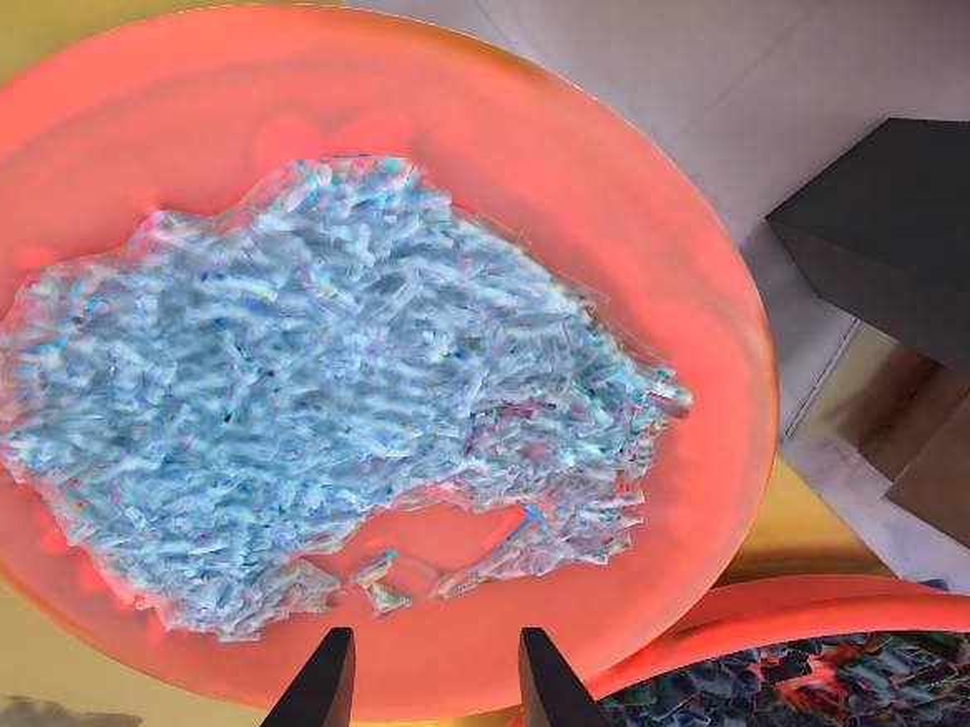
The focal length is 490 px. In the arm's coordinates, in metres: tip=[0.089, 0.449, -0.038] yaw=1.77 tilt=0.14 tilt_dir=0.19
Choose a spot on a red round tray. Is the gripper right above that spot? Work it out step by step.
Red round tray: at (763, 624)
Where the gripper would land: (437, 480)
Gap right in the image ≈ 0.094 m
Gap up in the image ≈ -0.038 m
Image right, in the arm's axes = (cos(yaw), sin(yaw)) = (cos(1.77), sin(1.77)) = (-0.198, 0.980)
Image up, in the arm's axes = (-sin(yaw), cos(yaw)) = (-0.980, -0.198)
Move = gap right · image right + gap up · image up = 0.094 · (-0.198, 0.980) + (-0.038) · (-0.980, -0.198) = (0.019, 0.100) m
Goal = tip + move = (0.089, 0.449) + (0.019, 0.100) = (0.108, 0.549) m
Length of the move = √(0.019² + 0.100²) = 0.102 m
Lined up (within 0.02 m)? 0.102 ≥ 0.02, so no
